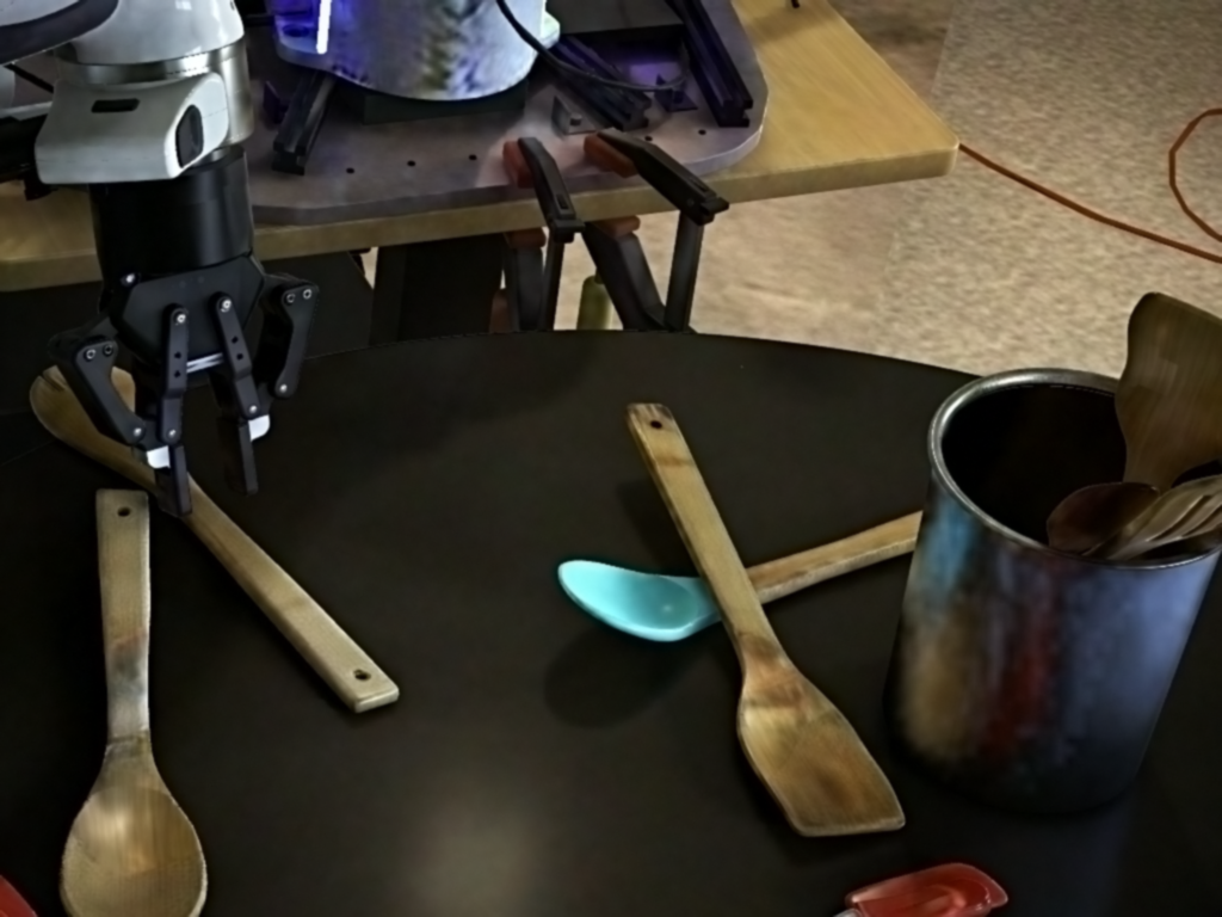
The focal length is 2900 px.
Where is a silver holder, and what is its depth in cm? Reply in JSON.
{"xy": [1090, 645], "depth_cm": 127.2}
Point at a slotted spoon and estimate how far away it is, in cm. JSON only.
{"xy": [1190, 505], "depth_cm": 117.0}
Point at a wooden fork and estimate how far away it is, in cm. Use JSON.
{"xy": [319, 639], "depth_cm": 135.7}
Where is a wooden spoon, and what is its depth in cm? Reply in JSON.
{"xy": [112, 855], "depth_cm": 123.0}
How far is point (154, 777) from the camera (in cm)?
126.9
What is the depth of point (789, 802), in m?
1.303
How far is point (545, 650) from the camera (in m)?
1.387
